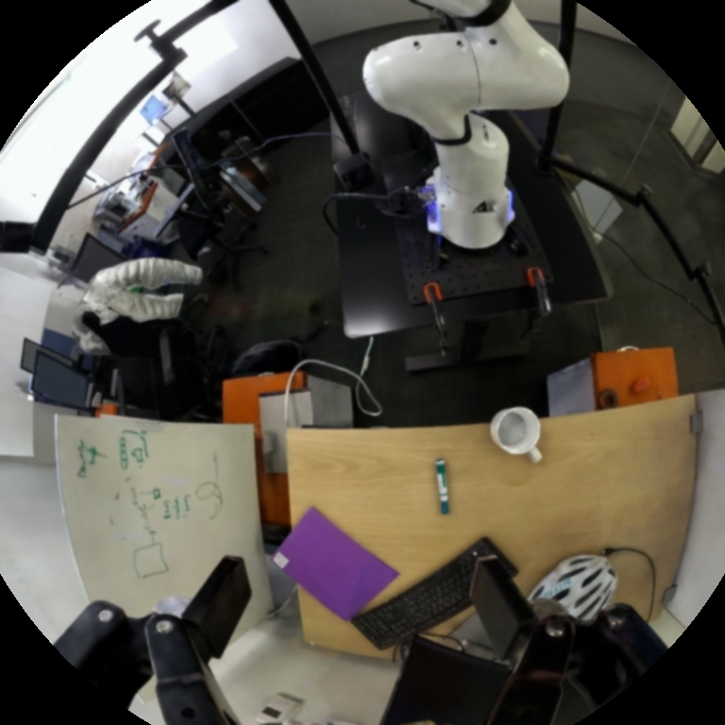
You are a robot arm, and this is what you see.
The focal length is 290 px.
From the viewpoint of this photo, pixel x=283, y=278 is 70.7 in away.
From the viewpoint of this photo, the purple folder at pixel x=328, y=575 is 24.4 in away.
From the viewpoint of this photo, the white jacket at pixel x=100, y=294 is 33.5 in away.
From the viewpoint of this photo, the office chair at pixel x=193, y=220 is 55.4 in away.
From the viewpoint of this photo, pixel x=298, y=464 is 27.9 in away.
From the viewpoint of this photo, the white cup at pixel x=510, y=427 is 21.9 in away.
